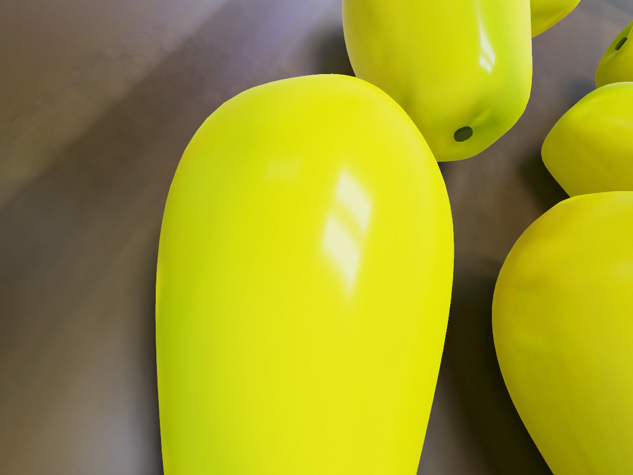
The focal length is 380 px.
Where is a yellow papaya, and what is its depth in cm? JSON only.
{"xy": [329, 377], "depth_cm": 5.6}
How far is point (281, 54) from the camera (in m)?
0.176
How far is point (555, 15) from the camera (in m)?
0.185
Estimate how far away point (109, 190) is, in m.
0.124
